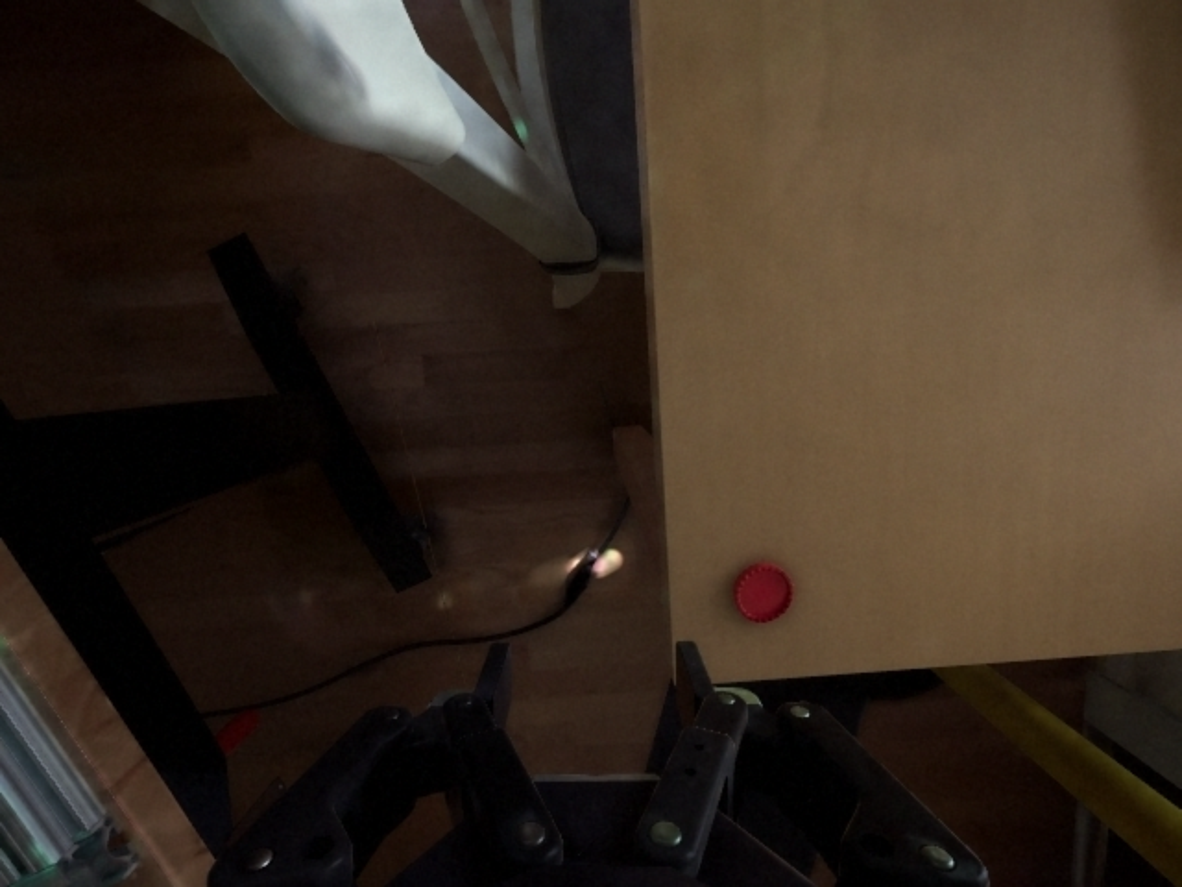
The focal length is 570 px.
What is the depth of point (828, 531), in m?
0.314
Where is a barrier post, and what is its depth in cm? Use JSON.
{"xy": [1061, 749], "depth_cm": 67.9}
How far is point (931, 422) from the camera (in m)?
0.307
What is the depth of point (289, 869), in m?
0.102
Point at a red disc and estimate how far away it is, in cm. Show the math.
Pixel: (771, 584)
Endpoints: (742, 613), (784, 571)
Span in pixels = sqrt((784 - 742)^2 + (613 - 571)^2) = 59 px
Real span: about 3.3 cm
Distance from the camera = focal length * real span / span in pixels = 570 * 3.3 / 59 = 31.9 cm
